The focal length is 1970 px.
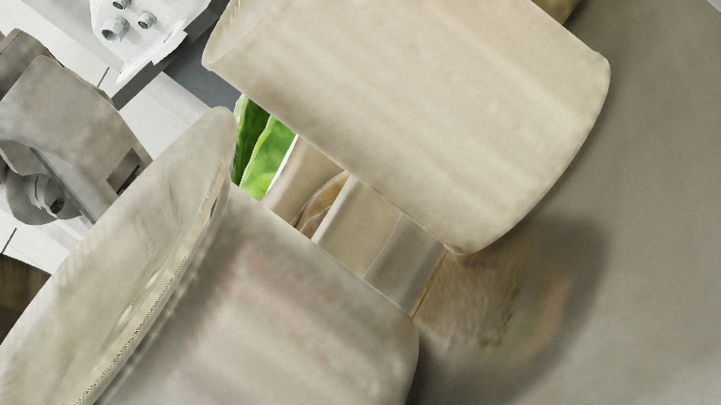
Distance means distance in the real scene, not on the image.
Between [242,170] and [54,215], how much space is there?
50.7cm

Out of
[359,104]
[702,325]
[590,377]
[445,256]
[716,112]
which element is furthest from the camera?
[445,256]

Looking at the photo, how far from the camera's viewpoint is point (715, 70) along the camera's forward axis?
2.519 feet

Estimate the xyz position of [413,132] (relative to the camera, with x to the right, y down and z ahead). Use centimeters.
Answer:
(2.2, -2.9, 82.2)

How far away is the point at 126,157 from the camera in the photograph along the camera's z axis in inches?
41.19

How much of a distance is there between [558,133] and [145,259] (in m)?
0.20

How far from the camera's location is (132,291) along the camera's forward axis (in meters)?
0.87

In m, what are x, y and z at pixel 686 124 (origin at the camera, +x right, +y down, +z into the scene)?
(0.125, -0.030, 0.759)

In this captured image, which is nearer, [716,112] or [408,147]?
[716,112]

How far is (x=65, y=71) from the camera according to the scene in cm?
102.6

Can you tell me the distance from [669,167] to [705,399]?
0.16 m

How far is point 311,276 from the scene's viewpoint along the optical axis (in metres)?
0.82

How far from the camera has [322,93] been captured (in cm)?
81.8

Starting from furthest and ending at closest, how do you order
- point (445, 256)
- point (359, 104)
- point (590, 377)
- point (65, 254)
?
point (65, 254) > point (445, 256) > point (359, 104) > point (590, 377)

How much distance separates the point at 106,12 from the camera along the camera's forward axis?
1.90 m

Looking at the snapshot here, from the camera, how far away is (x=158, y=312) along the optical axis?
0.77 meters

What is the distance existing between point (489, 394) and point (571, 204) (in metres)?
0.10

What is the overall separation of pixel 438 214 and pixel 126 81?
1120 mm

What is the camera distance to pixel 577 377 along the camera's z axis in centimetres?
69.7

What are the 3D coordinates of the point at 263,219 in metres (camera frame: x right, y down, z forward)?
(-0.041, 0.007, 0.823)

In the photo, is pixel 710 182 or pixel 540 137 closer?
pixel 710 182

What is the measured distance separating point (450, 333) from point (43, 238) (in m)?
1.72

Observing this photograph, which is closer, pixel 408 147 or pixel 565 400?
pixel 565 400
